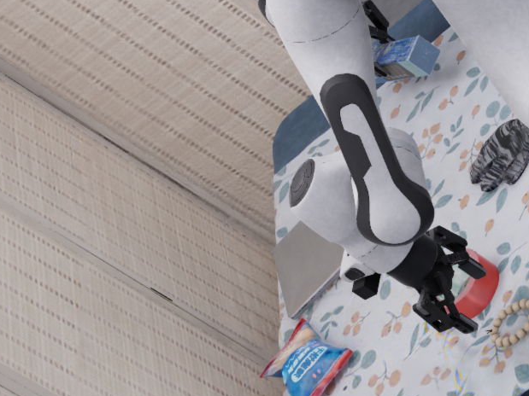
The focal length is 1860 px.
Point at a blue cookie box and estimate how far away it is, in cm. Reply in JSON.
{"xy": [404, 54], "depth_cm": 312.8}
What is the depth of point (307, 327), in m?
3.078
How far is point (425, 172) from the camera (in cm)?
308.6
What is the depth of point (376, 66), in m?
3.179
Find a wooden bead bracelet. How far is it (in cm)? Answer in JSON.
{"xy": [494, 329], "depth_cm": 269.7}
